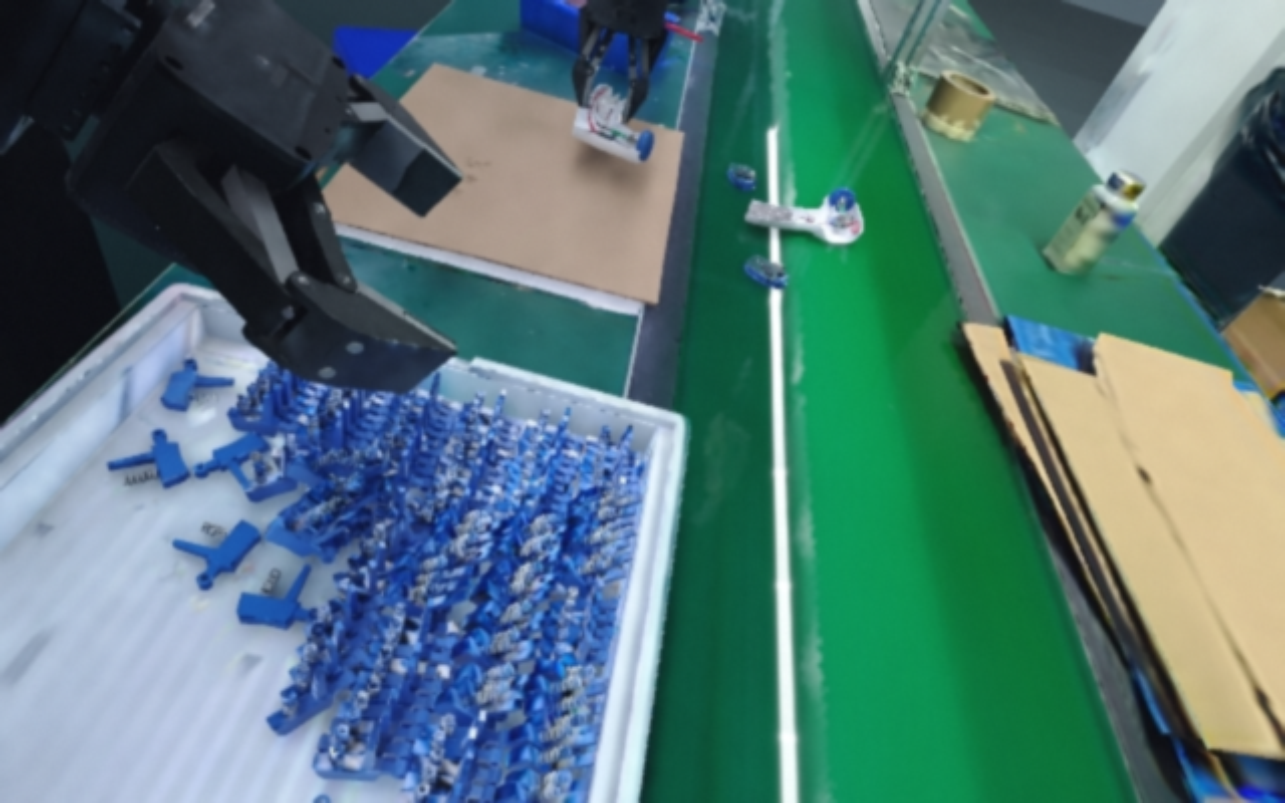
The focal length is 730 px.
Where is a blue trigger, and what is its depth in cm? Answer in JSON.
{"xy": [237, 545], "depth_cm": 37.2}
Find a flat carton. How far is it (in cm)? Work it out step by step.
Pixel: (1077, 506)
Edges: (999, 359), (1182, 738)
Size in the image = sqrt((1182 - 999)**2 + (738 - 359)**2) = 421 px
Real size ~ 35.4 cm
Distance = focal length * real size / size in the image = 730 * 35.4 / 421 = 61.4 cm
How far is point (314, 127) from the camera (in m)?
0.22
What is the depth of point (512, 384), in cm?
47.1
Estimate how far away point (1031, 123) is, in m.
1.35
